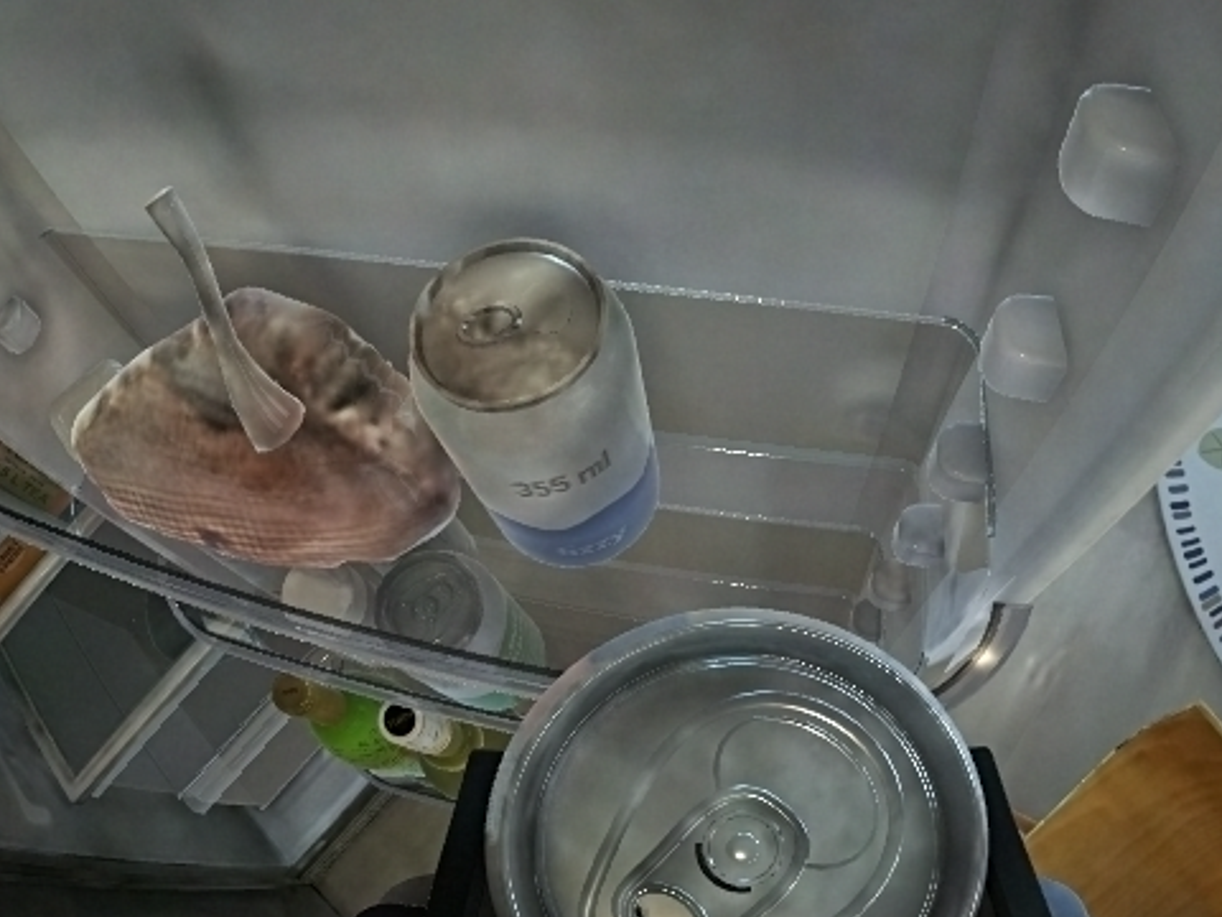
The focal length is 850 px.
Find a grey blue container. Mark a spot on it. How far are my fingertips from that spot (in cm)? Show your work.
Where the fingertips would meet: at (732, 761), depth ≈ 12.5 cm
Grey blue container: at (546, 368), depth ≈ 21.3 cm
Ahead = object depth − fingertip depth = 21.3 − 12.5 = 8.8 cm
Right of the fingertips ≈ -4.6 cm
Down from the fingertips ≈ -6.1 cm
Straight-line distance = √(ahead² + right² + down²) = √(8.8² + (-4.6)² + (-6.1)²) = 11.7 cm
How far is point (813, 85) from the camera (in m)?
0.190
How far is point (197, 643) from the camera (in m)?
0.744
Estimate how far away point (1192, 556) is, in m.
1.359
